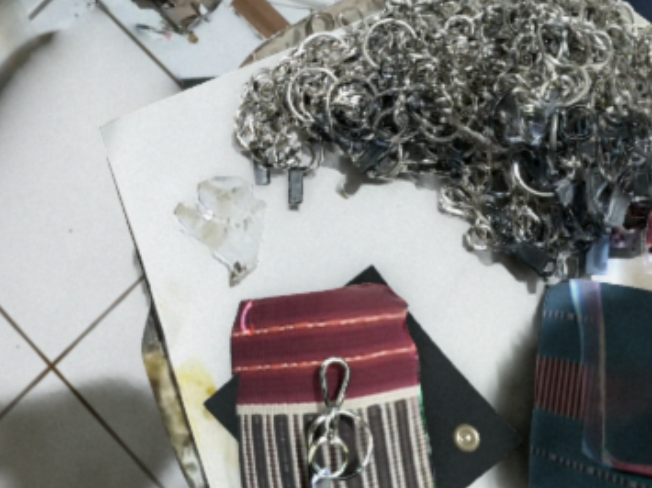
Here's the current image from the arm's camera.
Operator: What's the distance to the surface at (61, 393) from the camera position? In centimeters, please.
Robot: ~45.4 cm
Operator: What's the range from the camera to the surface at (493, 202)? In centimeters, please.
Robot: ~24.1 cm
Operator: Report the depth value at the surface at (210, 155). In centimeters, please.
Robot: ~25.8 cm
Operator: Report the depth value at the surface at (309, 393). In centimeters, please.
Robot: ~21.1 cm
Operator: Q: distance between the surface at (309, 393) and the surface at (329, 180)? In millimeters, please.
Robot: ~117 mm
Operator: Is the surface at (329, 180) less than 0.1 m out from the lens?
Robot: no
